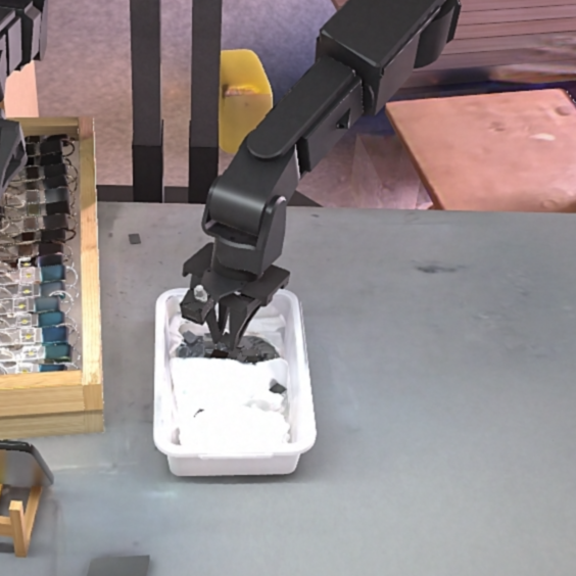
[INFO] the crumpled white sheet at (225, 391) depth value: 130 cm
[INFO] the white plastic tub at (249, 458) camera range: 118 cm
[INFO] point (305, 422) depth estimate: 121 cm
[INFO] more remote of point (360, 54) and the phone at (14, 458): point (360, 54)
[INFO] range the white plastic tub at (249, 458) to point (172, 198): 129 cm
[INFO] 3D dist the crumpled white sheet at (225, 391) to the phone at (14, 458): 29 cm
